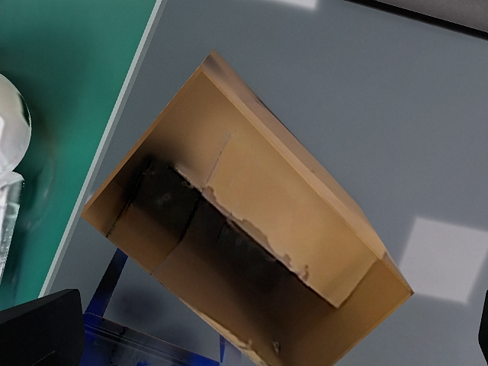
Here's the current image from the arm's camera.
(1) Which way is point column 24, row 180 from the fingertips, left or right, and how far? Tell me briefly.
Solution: 13.9 cm to the left, roughly.
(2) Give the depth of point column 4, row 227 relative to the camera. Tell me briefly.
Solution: 28.1 cm from the camera.
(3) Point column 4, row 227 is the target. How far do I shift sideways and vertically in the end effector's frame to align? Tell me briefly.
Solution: You'd move 14.7 cm to the left and 5.2 cm down.
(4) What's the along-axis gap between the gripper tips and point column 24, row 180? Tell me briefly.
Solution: That'd be 17.9 cm.
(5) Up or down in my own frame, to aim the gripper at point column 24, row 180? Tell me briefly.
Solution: The gripper should go down.
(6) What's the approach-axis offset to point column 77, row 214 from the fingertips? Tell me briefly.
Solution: I'd say 19.1 cm.
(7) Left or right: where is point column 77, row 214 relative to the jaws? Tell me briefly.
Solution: My answer: left.
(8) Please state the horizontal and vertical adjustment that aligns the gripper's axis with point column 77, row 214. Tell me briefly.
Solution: It's 11.4 cm to the left and 5.6 cm down.
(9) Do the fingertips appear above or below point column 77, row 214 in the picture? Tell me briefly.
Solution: In the picture, the fingertips are below point column 77, row 214.
